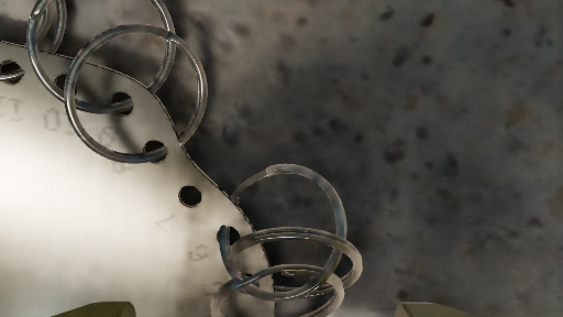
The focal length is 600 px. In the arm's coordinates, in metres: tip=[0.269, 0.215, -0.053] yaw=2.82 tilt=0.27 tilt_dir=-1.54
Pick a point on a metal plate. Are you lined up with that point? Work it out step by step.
Metal plate: pixel (54, 170)
Where the gripper would land: (270, 297)
Error right in the picture ≈ -0.037 m
Error up in the picture ≈ 0.022 m
Picture right, in the arm's axes = (cos(yaw), sin(yaw)) = (cos(2.82), sin(2.82)) = (-0.949, 0.316)
Picture up, in the arm's axes = (-sin(yaw), cos(yaw)) = (-0.316, -0.949)
Move = error right × picture right + error up × picture up = -0.037 × (-0.949, 0.316) + 0.022 × (-0.316, -0.949) = (0.028, -0.033) m
Goal = tip + move = (0.269, 0.215) + (0.028, -0.033) = (0.297, 0.182) m
Distance to move = √(0.028² + (-0.033)²) = 0.043 m
Lined up (within 0.02 m)? 0.043 ≥ 0.02, so no
